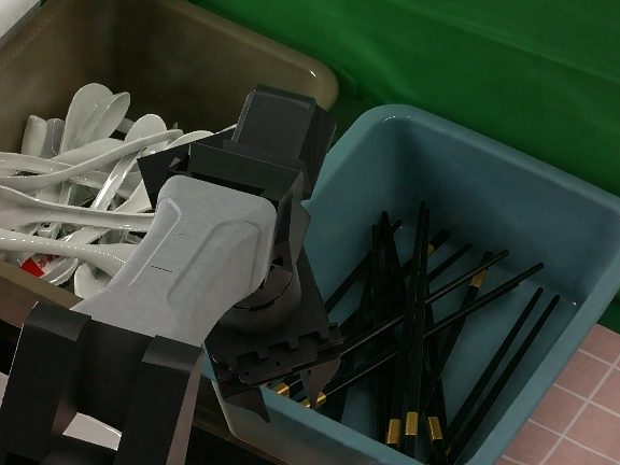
Input: Give me the depth of pixel column 93, row 87. Answer in a sentence.
Output: It's about 2.2 m away.
Input: What's the camera's distance to pixel column 34, row 337? Tell me briefly.
Output: Somewhere near 1.5 m.
Input: how far behind pixel column 61, row 402, depth-wise, is the black chopstick at pixel column 413, row 380? Tell me briefly.
Output: About 0.6 m further away.
Input: Give me the depth of pixel column 243, row 23. Answer in a sentence.
Output: Pixel column 243, row 23 sits about 2.2 m away.
